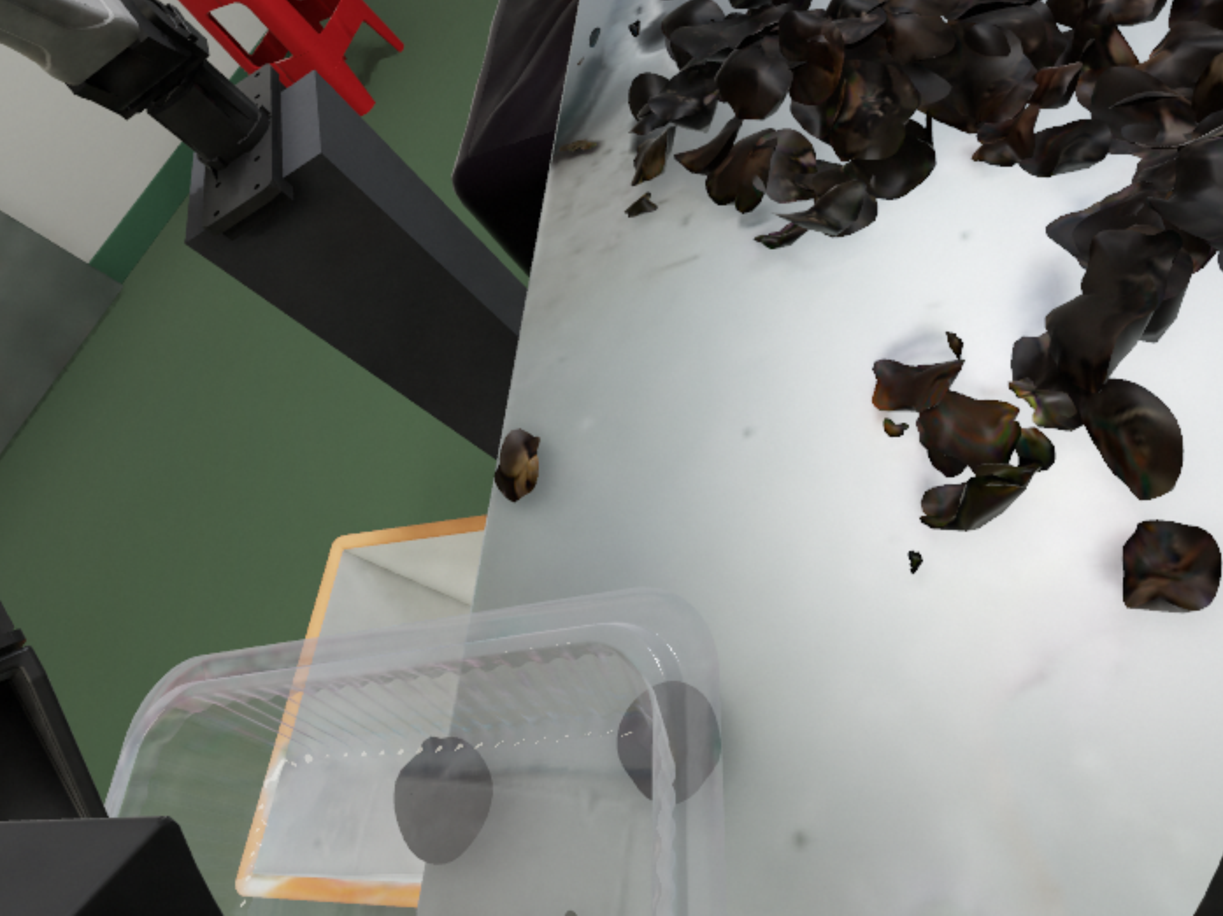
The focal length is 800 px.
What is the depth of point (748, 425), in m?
0.350
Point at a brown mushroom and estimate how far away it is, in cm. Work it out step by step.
Position in the image: (518, 472)
Endpoints: (510, 501), (526, 431)
Size in pixels = sqrt((526 - 510)^2 + (501 - 431)^2) = 72 px
True size: about 3.6 cm
Distance from the camera = focal length * true size / size in pixels = 800 * 3.6 / 72 = 40.0 cm
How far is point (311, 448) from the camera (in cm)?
171.1
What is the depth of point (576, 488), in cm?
37.0
